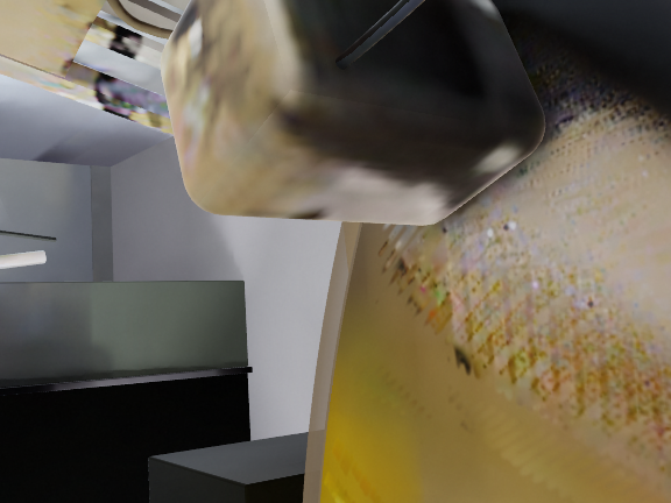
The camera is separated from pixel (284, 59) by 20.3cm.
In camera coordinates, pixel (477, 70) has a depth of 25.2cm.
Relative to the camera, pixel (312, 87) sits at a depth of 20.4cm.
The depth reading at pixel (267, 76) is 20.4cm.
